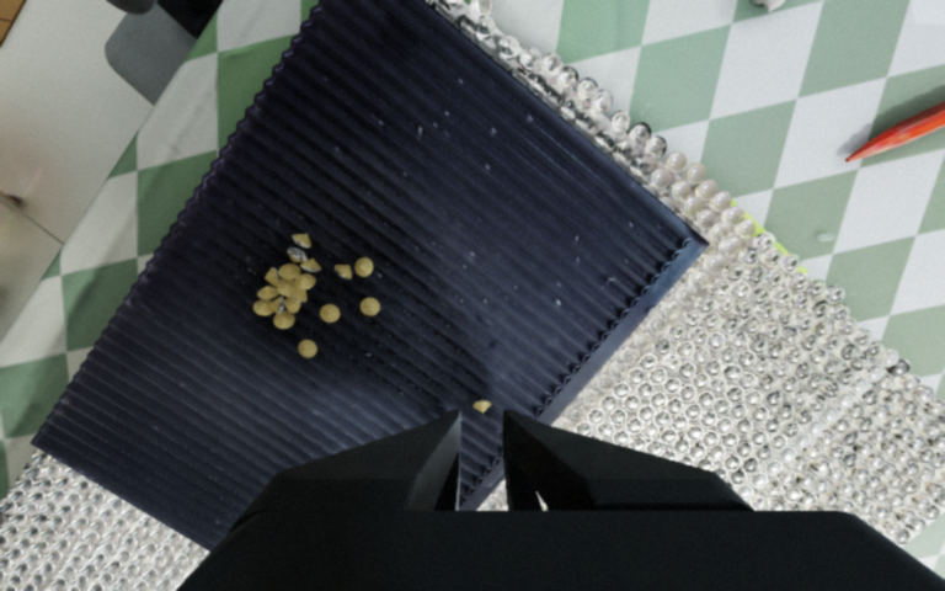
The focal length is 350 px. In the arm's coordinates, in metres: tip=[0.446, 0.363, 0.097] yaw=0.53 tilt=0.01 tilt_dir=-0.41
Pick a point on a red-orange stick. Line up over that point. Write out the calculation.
Red-orange stick: at (922, 118)
Where the gripper would land: (481, 414)
Gap right in the picture ≈ 0.160 m
Gap up in the picture ≈ 0.105 m
Picture right, in the arm's axes = (cos(yaw), sin(yaw)) = (cos(0.53), sin(0.53)) = (0.863, 0.506)
Picture up, in the arm's axes = (-sin(yaw), cos(yaw)) = (-0.506, 0.863)
Move = gap right * picture right + gap up * picture up = 0.160 * (0.863, 0.506) + 0.105 * (-0.506, 0.863) = (0.085, 0.172) m
Target = tip + move = (0.446, 0.363) + (0.085, 0.172) = (0.531, 0.535) m
Length of the move = sqrt(0.085^2 + 0.172^2) = 0.192 m
Lined up to begin with (within 0.02 m)? 0.192 >= 0.02, so no
